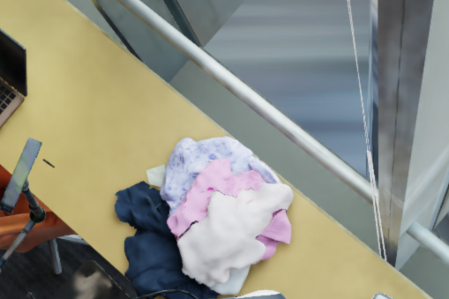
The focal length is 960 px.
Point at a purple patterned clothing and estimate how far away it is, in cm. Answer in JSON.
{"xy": [185, 172], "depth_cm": 244.1}
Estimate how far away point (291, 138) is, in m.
2.314
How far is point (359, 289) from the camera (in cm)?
238.5
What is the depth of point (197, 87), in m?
3.324
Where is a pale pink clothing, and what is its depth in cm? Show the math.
Position in the image: (235, 228)
Edge pixels: (197, 281), (268, 183)
Size in pixels = sqrt((268 - 197)^2 + (281 - 183)^2) = 121 px
True size: about 29.9 cm
Distance = focal length * true size / size in pixels = 960 * 29.9 / 121 = 237.2 cm
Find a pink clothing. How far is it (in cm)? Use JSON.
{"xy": [221, 171], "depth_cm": 242.8}
